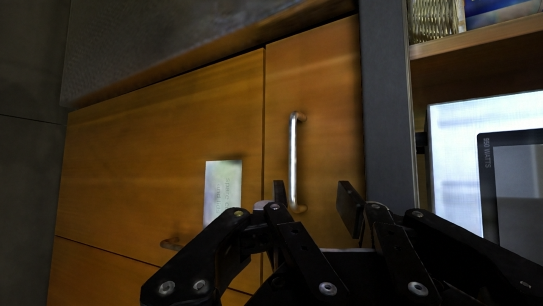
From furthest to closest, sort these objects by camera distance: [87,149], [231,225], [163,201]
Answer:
[87,149]
[163,201]
[231,225]

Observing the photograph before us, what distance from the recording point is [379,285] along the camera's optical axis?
78mm

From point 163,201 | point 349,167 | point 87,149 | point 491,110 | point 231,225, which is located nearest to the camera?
point 231,225

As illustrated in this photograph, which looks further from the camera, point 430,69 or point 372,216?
point 430,69

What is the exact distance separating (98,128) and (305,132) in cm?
47.8

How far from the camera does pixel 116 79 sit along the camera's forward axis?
1.430 ft

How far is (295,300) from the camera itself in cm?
7.2

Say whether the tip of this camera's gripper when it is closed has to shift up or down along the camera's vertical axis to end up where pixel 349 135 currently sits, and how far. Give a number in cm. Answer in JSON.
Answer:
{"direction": "up", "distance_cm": 4.5}

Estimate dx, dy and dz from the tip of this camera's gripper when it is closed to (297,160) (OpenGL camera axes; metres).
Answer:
(0.002, 0.020, -0.093)

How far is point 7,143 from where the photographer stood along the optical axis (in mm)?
591

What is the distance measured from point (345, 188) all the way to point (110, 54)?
20.32 inches

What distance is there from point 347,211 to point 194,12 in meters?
0.331

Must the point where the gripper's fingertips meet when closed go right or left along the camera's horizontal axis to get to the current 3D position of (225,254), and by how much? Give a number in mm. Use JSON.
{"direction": "left", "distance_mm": 45}

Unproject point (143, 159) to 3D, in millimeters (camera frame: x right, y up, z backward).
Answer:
(-222, -11, -416)

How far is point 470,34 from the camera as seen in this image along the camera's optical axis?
0.895 feet

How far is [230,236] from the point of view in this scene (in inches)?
4.00

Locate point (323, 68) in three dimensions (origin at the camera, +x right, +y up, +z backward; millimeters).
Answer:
(56, 91, -260)

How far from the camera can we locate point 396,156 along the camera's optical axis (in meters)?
0.191

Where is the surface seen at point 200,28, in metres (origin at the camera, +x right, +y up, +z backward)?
(-0.095, 0.166, -0.321)

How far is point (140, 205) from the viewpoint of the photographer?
40.5cm

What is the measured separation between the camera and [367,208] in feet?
0.396

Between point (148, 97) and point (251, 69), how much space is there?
22.5 centimetres

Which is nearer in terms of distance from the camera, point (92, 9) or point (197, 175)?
point (197, 175)

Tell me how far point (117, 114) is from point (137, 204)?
19.3cm

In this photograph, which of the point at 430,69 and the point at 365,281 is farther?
the point at 430,69

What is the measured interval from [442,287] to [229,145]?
26.9 cm

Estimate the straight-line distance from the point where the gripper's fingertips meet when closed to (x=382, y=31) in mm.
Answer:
154
